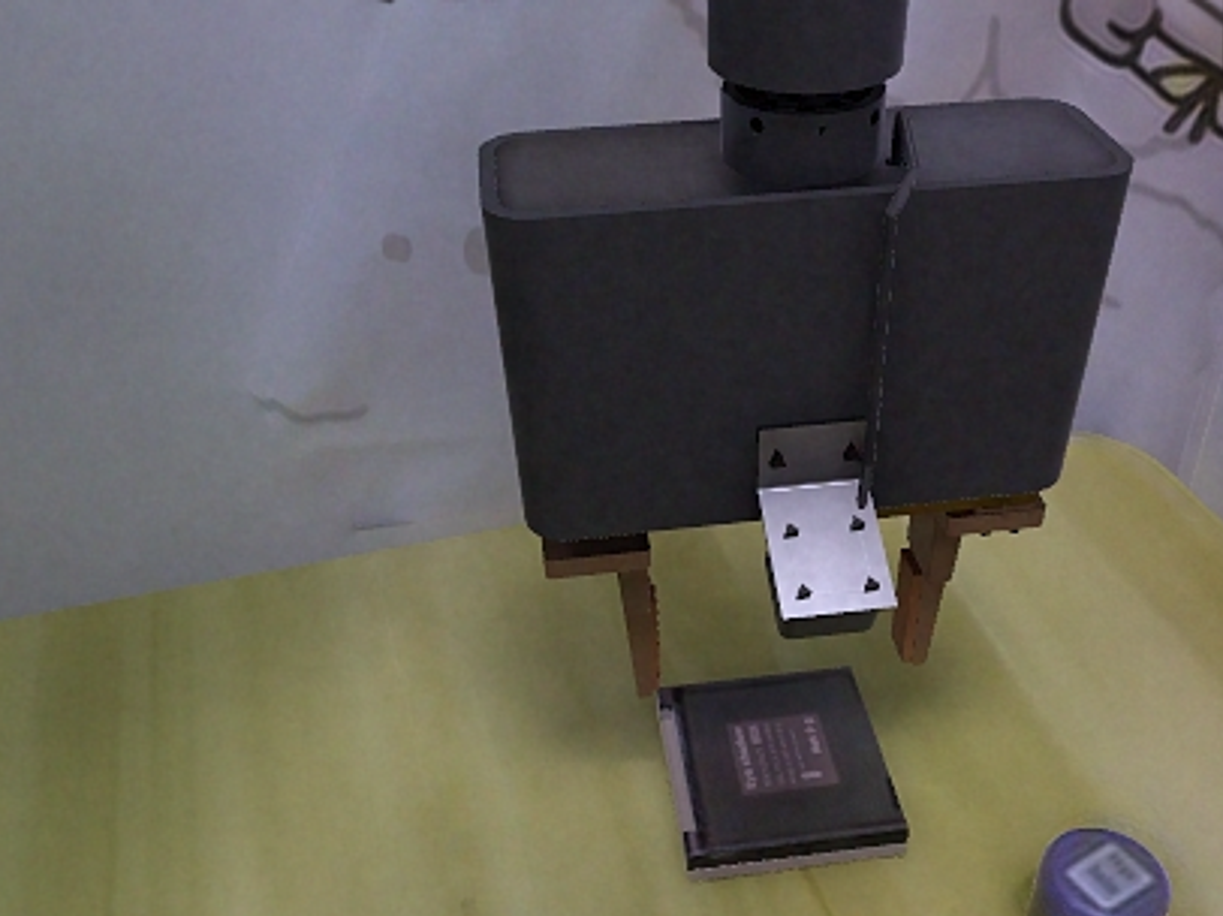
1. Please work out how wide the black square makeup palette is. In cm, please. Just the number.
6.5
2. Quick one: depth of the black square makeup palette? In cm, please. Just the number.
37.6
